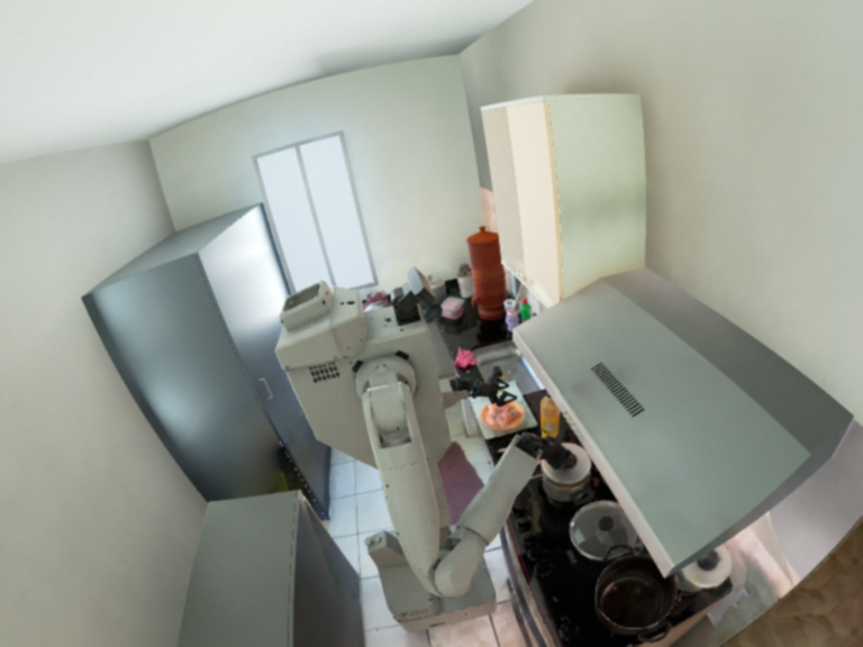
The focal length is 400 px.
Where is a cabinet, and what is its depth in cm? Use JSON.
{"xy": [537, 254], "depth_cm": 121.8}
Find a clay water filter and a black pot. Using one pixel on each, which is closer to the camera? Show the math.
Clay water filter: pixel (491, 276), depth ≈ 240.8 cm
Black pot: pixel (626, 598), depth ≈ 85.2 cm
Compare the depths: 85.2 < 240.8
Closer: black pot
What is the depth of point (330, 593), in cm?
143.9
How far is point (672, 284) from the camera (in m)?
1.009
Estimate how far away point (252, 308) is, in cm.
201.6
